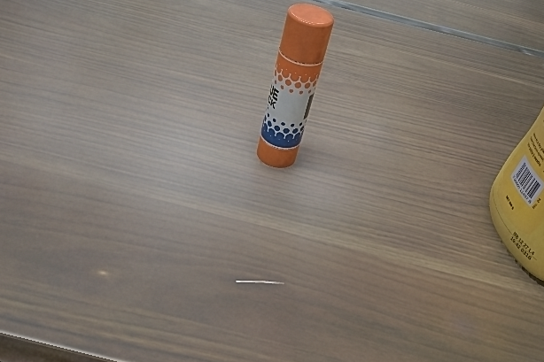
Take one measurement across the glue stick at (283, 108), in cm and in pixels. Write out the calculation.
Actual span: about 2.7 cm
Opposite edges: (266, 104), (308, 115)
Apparent span = sqrt((308 - 266)^2 + (115 - 104)^2) = 43 px
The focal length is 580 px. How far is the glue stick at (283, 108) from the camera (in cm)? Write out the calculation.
Depth = focal length * actual span / apparent span = 580 * 2.7 / 43 = 36.4 cm
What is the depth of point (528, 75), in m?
0.581
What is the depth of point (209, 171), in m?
0.374
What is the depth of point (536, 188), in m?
0.348
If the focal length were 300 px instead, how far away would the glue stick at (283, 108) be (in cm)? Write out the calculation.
Depth = focal length * actual span / apparent span = 300 * 2.7 / 43 = 18.8 cm
